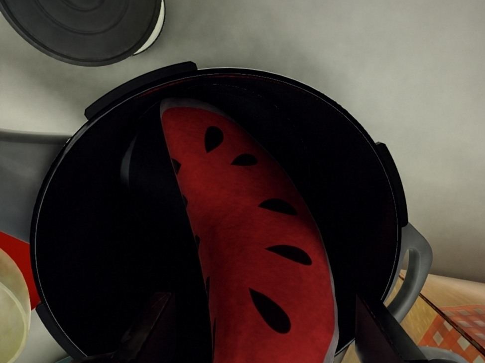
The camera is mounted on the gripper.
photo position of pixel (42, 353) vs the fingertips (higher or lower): lower
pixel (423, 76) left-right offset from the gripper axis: 9.2 centimetres to the right
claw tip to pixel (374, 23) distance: 15.0 centimetres
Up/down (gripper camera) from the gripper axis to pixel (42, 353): down
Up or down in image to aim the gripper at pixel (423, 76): up
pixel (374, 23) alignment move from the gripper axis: 5.9 centimetres to the right, then 12.2 centimetres up
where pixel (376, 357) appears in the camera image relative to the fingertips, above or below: below
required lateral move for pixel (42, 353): left
